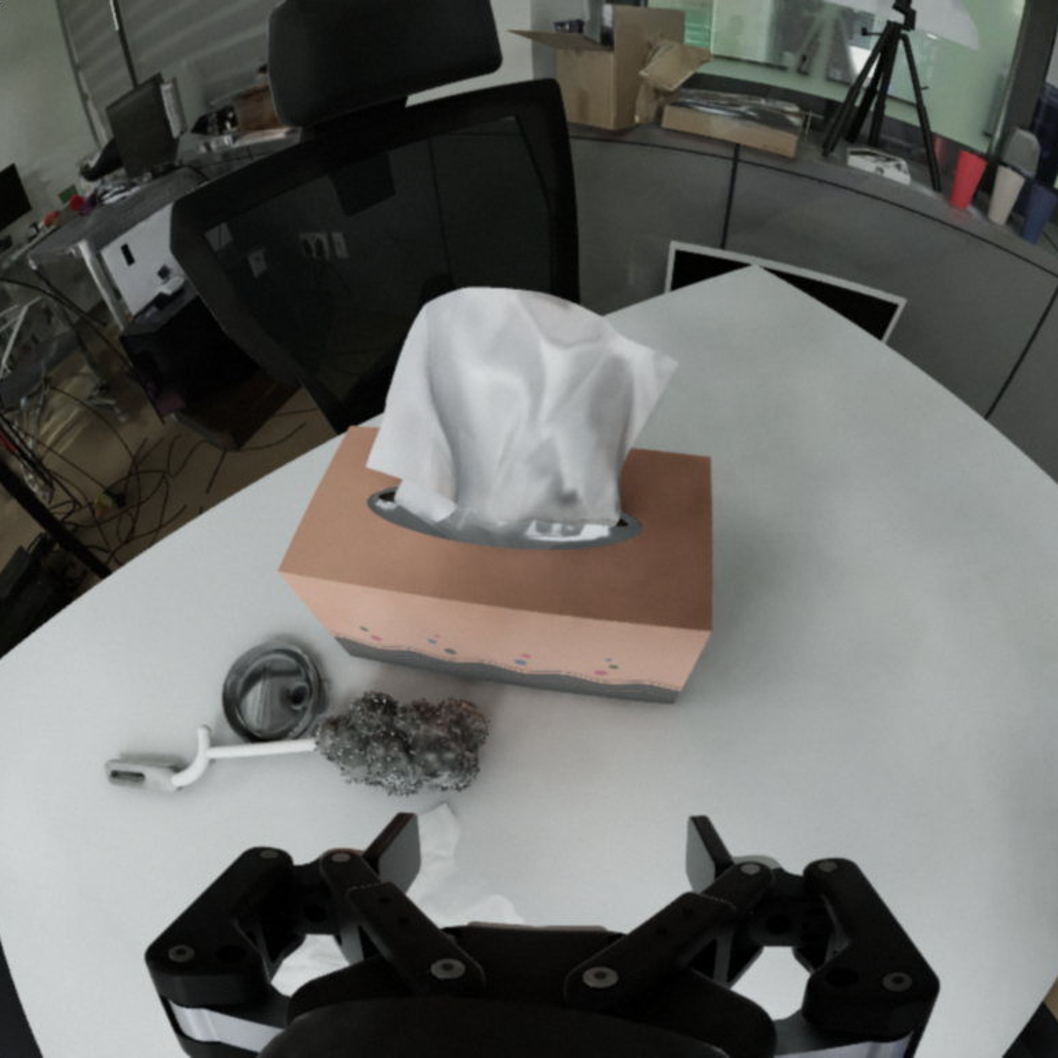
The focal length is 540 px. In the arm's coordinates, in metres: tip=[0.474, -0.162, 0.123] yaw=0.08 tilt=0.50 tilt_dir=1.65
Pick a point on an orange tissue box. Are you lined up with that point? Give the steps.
Orange tissue box: pixel (482, 602)
Where the gripper would land: (564, 846)
Error right in the picture ~ -0.039 m
Error up in the picture ~ 0.110 m
Picture right, in the arm's axes = (cos(yaw), sin(yaw)) = (cos(0.08), sin(0.08)) = (0.997, 0.080)
Picture up, in the arm's axes = (-sin(yaw), cos(yaw)) = (-0.080, 0.997)
Move = error right * picture right + error up * picture up = -0.039 * (0.997, 0.080) + 0.110 * (-0.080, 0.997) = (-0.048, 0.107) m
New position = tip + move = (0.474, -0.162) + (-0.048, 0.107) = (0.426, -0.055) m
Length of the move = sqrt((-0.048)**2 + 0.107**2) = 0.117 m
Lined up (within 0.02 m)? 0.117 >= 0.02, so no
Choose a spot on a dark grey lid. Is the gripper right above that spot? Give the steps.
Dark grey lid: pixel (278, 681)
Where the gripper would land: (564, 846)
Error right in the picture ~ -0.214 m
Error up in the picture ~ 0.097 m
Picture right, in the arm's axes = (cos(yaw), sin(yaw)) = (cos(0.08), sin(0.08)) = (0.997, 0.080)
Picture up, in the arm's axes = (-sin(yaw), cos(yaw)) = (-0.080, 0.997)
Move = error right * picture right + error up * picture up = -0.214 * (0.997, 0.080) + 0.097 * (-0.080, 0.997) = (-0.221, 0.080) m
New position = tip + move = (0.474, -0.162) + (-0.221, 0.080) = (0.253, -0.082) m
Length of the move = sqrt((-0.221)**2 + 0.080**2) = 0.235 m
Lined up (within 0.02 m)? 0.235 >= 0.02, so no
